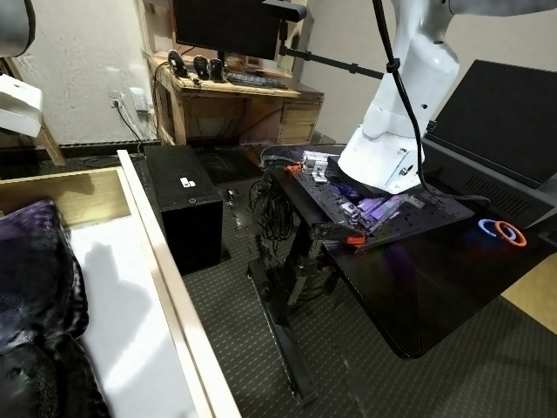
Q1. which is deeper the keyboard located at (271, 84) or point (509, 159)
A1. The keyboard located at (271, 84).

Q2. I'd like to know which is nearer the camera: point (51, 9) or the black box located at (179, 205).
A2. The black box located at (179, 205).

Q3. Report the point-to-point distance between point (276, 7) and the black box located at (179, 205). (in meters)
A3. ~0.727 metres.

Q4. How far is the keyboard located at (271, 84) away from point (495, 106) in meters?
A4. ~1.143 metres.

